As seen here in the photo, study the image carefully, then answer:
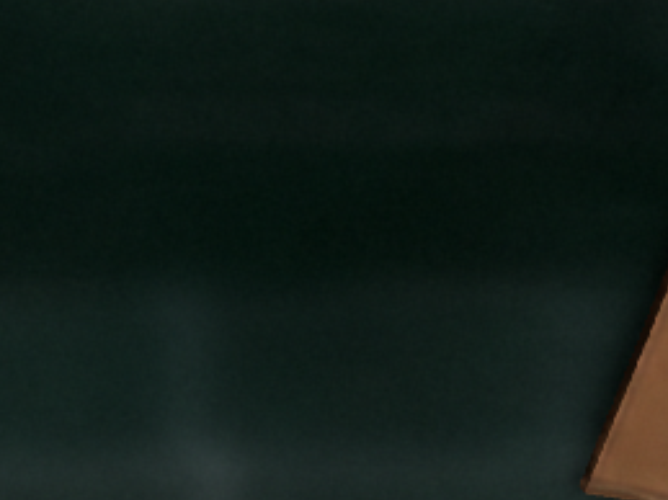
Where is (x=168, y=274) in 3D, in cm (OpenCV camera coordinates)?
(-4.0, 0.6, 14.6)

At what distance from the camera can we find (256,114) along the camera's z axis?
0.139 m

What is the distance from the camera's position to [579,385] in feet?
0.556

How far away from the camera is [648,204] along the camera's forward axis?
0.520ft

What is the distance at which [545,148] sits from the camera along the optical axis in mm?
151

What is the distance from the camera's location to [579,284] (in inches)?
6.36

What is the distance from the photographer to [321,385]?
0.159 meters

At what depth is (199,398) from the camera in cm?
15.6

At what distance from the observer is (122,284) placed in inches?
5.70

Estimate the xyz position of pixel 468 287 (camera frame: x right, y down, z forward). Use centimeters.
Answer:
(2.9, 1.0, 15.8)

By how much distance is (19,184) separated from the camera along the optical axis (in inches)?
5.32

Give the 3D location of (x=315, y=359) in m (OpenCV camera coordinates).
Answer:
(-0.006, 0.028, 0.157)
